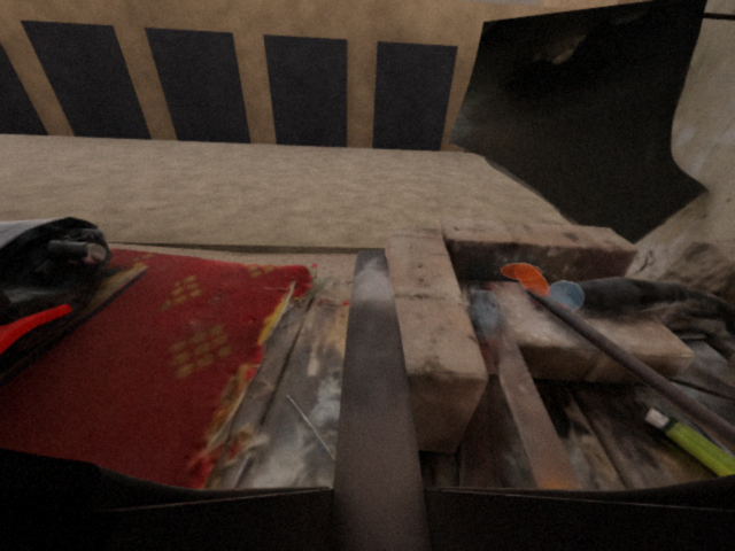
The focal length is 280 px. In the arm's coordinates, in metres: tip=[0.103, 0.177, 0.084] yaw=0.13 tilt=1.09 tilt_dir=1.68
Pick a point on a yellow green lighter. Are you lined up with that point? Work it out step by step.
Yellow green lighter: pixel (685, 435)
Spot straight below the gripper: below the image
Error right in the image ≈ 0.254 m
Error up in the image ≈ 0.093 m
Image right, in the arm's axes = (cos(yaw), sin(yaw)) = (cos(0.13), sin(0.13)) = (0.992, 0.130)
Image up, in the arm's axes = (-sin(yaw), cos(yaw)) = (-0.130, 0.992)
Move = error right * image right + error up * image up = 0.254 * (0.992, 0.130) + 0.093 * (-0.130, 0.992) = (0.240, 0.125) m
New position = tip + move = (0.103, 0.177) + (0.240, 0.125) = (0.343, 0.302) m
Distance to move = sqrt(0.240^2 + 0.125^2) = 0.271 m
Lined up (within 0.02 m)? 0.271 >= 0.02, so no
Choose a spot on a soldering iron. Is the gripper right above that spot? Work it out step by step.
Soldering iron: pixel (611, 350)
Spot straight below the gripper: below the image
Error right in the image ≈ 0.188 m
Error up in the image ≈ 0.124 m
Image right, in the arm's axes = (cos(yaw), sin(yaw)) = (cos(0.13), sin(0.13)) = (0.992, 0.130)
Image up, in the arm's axes = (-sin(yaw), cos(yaw)) = (-0.130, 0.992)
Move = error right * image right + error up * image up = 0.188 * (0.992, 0.130) + 0.124 * (-0.130, 0.992) = (0.170, 0.147) m
New position = tip + move = (0.103, 0.177) + (0.170, 0.147) = (0.273, 0.324) m
Distance to move = sqrt(0.170^2 + 0.147^2) = 0.225 m
Lined up (within 0.02 m)? 0.225 >= 0.02, so no
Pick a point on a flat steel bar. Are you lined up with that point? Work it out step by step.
Flat steel bar: pixel (519, 382)
Spot straight below the gripper: below the image
Error right in the image ≈ 0.109 m
Error up in the image ≈ 0.100 m
Image right, in the arm's axes = (cos(yaw), sin(yaw)) = (cos(0.13), sin(0.13)) = (0.992, 0.130)
Image up, in the arm's axes = (-sin(yaw), cos(yaw)) = (-0.130, 0.992)
Move = error right * image right + error up * image up = 0.109 * (0.992, 0.130) + 0.100 * (-0.130, 0.992) = (0.095, 0.113) m
New position = tip + move = (0.103, 0.177) + (0.095, 0.113) = (0.198, 0.290) m
Distance to move = sqrt(0.095^2 + 0.113^2) = 0.148 m
Lined up (within 0.02 m)? 0.148 >= 0.02, so no
